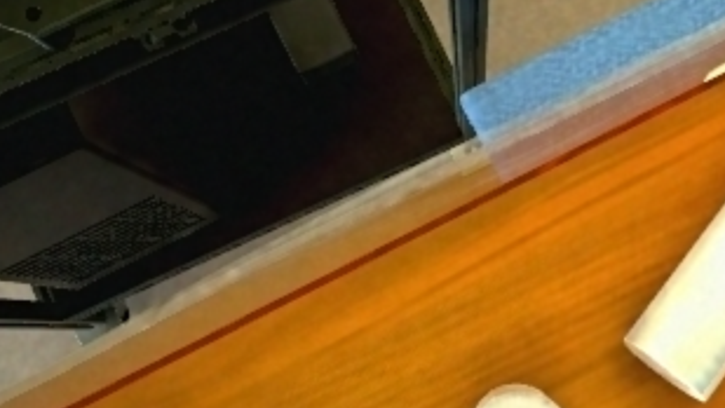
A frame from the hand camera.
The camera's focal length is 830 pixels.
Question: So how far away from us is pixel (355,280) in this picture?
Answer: ~0.269 meters

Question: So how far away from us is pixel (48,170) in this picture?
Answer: ~0.537 meters

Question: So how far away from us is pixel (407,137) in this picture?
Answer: ~0.806 meters

